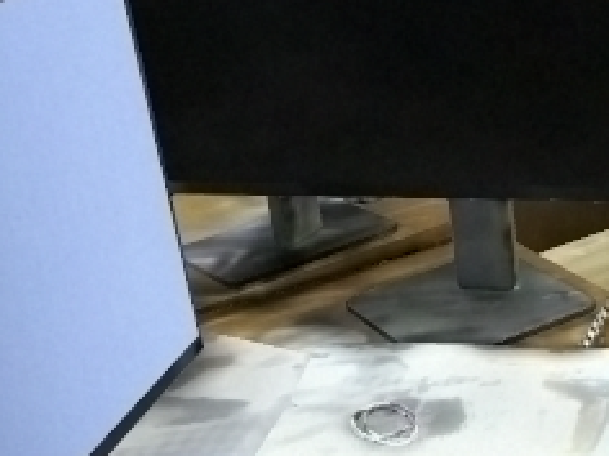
distance between point (592, 338) and the paper sheet at pixel (574, 426) - 0.17 metres
the paper sheet at pixel (574, 426) camera range - 1.20 metres
depth of point (530, 356) - 1.32 metres
